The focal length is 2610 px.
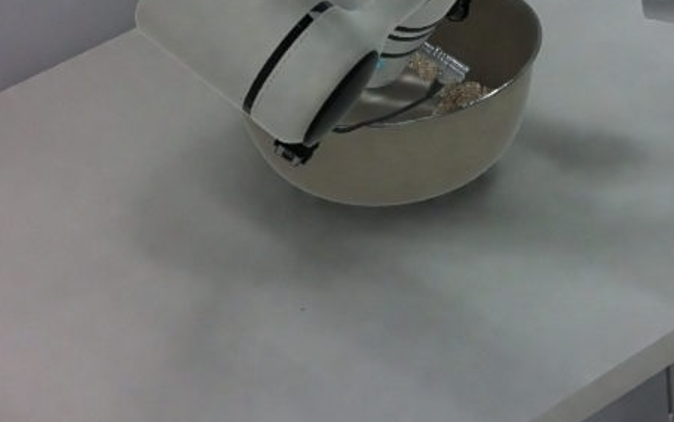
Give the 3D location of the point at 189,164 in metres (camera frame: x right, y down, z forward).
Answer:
(-0.104, -0.033, 1.833)

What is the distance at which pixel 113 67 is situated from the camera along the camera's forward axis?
1.970m

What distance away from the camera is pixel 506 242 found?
5.572 ft

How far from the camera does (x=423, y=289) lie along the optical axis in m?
1.664

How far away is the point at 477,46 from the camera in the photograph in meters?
1.835

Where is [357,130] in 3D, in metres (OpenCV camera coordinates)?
(0.013, -0.052, 1.670)

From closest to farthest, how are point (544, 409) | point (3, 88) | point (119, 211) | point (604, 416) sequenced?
point (544, 409) < point (119, 211) < point (3, 88) < point (604, 416)

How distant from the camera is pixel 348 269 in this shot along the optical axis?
1693 millimetres

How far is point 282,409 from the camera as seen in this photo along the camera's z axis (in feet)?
5.151

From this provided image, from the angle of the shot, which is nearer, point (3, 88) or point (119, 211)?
point (119, 211)

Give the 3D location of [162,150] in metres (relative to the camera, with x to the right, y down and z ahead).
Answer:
(-0.124, -0.043, 1.853)

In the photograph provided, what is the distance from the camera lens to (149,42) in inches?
78.68

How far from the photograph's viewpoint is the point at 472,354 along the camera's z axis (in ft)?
5.236

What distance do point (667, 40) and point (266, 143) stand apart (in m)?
0.348

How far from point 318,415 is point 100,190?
0.327m

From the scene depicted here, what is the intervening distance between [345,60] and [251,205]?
22.28 inches

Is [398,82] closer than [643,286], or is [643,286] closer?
[643,286]

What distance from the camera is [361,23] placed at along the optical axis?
123.6 cm

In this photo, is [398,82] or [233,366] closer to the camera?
[233,366]

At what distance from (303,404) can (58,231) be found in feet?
0.935

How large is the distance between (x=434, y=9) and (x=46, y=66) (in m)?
0.583

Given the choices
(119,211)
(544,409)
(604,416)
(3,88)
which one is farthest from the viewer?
(604,416)

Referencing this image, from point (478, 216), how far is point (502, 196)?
0.090 ft
